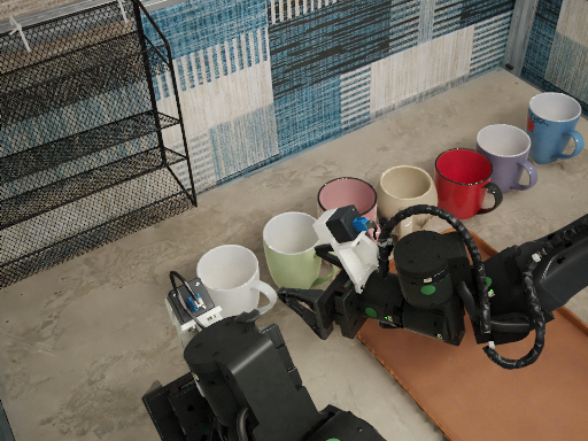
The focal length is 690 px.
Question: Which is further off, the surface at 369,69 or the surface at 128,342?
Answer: Probably the surface at 369,69.

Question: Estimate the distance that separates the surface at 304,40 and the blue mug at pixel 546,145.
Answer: Close to 17.5 in.

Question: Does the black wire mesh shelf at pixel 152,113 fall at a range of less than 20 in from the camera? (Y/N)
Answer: N

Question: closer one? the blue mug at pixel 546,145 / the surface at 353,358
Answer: Should be the surface at 353,358.

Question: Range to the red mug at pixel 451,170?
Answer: 44.9 in.

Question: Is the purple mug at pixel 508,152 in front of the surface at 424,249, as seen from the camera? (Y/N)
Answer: N

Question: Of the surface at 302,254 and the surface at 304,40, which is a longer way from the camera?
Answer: The surface at 304,40 is more distant.

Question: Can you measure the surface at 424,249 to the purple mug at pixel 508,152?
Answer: That's roughly 22.3 in.

